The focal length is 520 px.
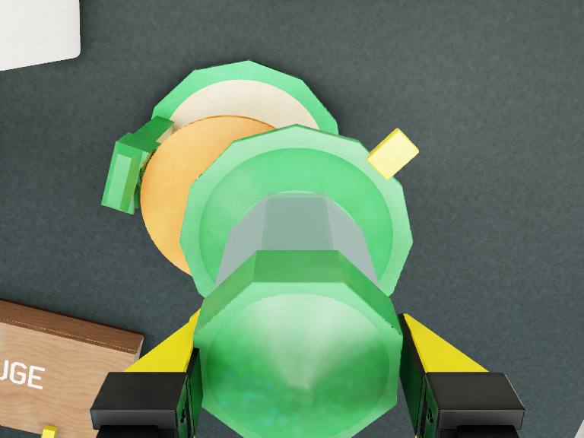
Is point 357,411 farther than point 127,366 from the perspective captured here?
No

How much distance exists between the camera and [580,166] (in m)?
0.40

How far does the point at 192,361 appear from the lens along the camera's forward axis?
0.15 metres

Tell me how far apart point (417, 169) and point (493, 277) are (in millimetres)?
121

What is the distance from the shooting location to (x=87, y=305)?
1.482 ft

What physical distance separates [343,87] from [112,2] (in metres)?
0.17

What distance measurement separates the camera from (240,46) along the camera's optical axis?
0.37 meters

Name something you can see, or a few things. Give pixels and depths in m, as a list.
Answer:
- green container [278, 266]: 0.153 m

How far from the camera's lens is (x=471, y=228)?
423 millimetres

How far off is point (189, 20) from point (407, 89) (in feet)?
0.54

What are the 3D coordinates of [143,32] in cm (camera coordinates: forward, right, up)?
(36.5, -10.5, 13.2)

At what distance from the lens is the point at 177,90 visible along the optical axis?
1.221 ft

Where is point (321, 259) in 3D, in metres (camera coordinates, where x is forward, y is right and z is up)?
(0.158, 0.009, -0.012)

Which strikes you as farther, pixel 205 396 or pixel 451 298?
pixel 451 298

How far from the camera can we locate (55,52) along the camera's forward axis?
332 millimetres

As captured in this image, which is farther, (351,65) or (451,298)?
(451,298)

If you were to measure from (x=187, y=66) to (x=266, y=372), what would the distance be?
0.927 ft

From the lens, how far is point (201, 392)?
15.6 centimetres
